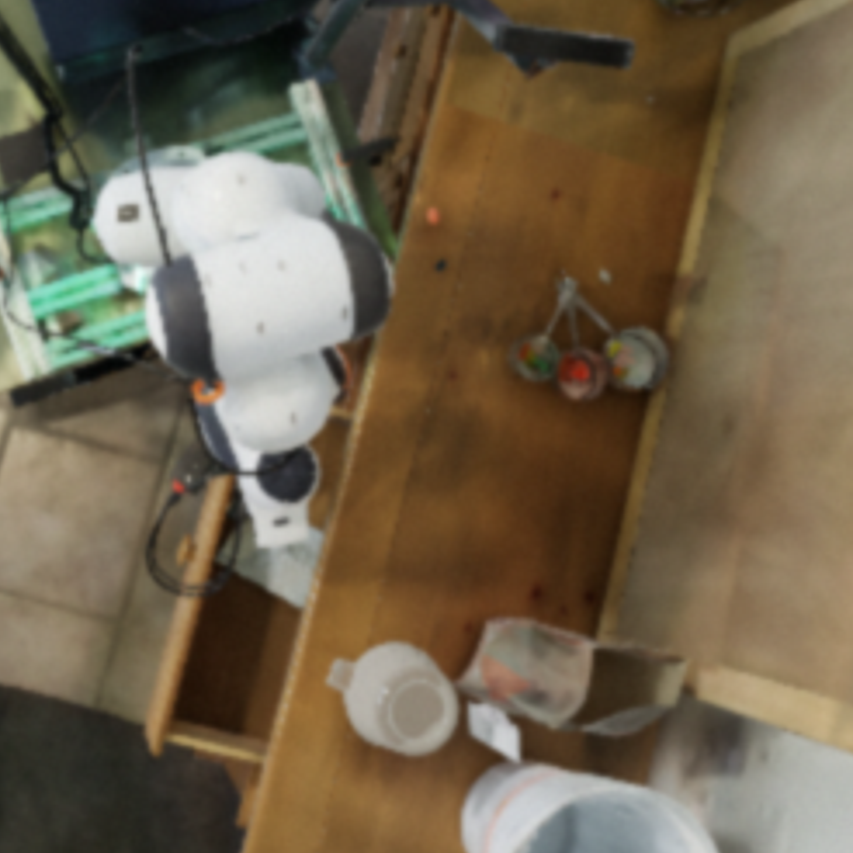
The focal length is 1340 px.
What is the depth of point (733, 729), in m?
1.623
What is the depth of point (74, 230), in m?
1.832
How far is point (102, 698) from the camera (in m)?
2.501
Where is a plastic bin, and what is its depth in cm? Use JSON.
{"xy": [476, 799], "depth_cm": 167.6}
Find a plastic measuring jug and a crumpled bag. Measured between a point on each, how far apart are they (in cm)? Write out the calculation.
Plastic measuring jug: pixel (410, 702), depth ≈ 160.7 cm
Crumpled bag: pixel (625, 681), depth ≈ 163.3 cm
Offset across the image ≈ 26.5 cm
Depth offset = 163.3 - 160.7 = 2.6 cm
Straight-line distance = sqrt(offset across the image^2 + depth offset^2) = sqrt(26.5^2 + 2.6^2) = 26.6 cm
